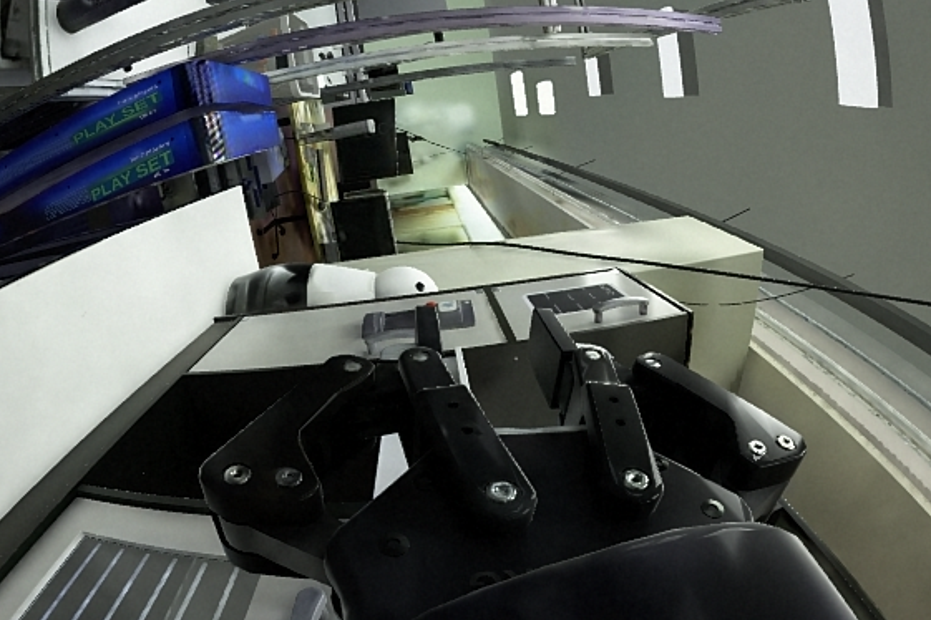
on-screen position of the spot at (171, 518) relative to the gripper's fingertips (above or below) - below
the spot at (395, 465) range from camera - 399 millimeters
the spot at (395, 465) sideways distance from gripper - left by 42 millimeters
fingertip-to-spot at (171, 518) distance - 374 millimeters
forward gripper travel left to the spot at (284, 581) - 33 millimeters
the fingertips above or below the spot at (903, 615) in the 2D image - above
